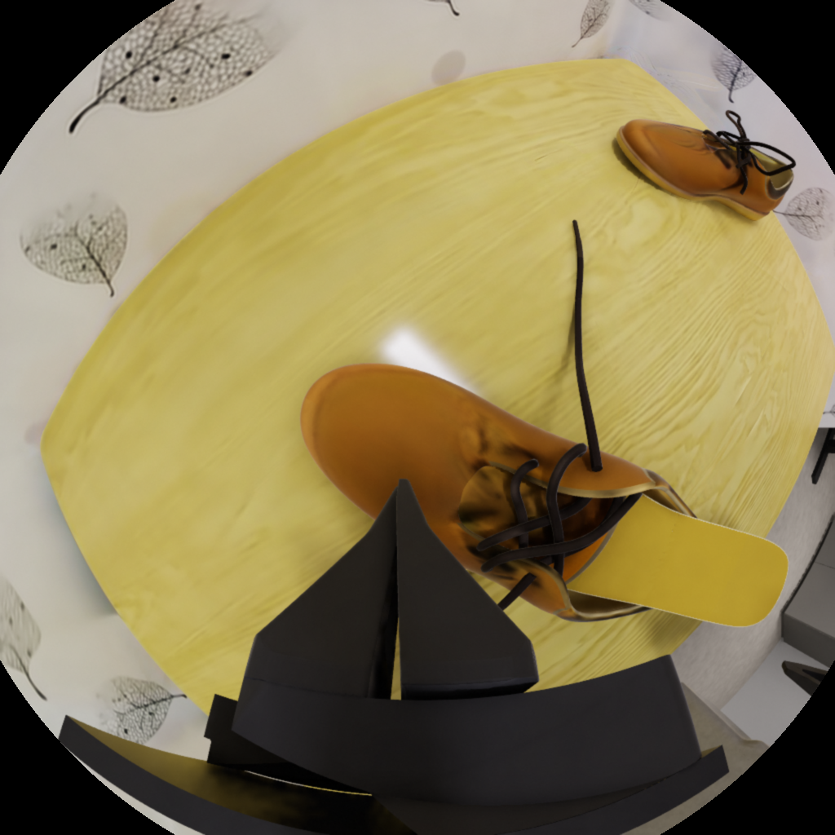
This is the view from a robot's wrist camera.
Before approaching the brown shoe at (692, 172), the arm must first move 26.8 centimetres to the right and 19.2 centimetres up.
Measured from the camera, the brown shoe at (692, 172) is 17.6 centimetres away.
In the end effector's own frame, reaching pixel (763, 333) takes a move of 38.4 centimetres to the right, 5.1 centimetres up and 14.8 centimetres forward.
Relative to the end effector, pixel (104, 469) falls on the left.
Aligning the TCP with pixel (155, 452) requires a shift to the left.
The gripper's remaining advance to be level with pixel (155, 452) is 7.9 centimetres.
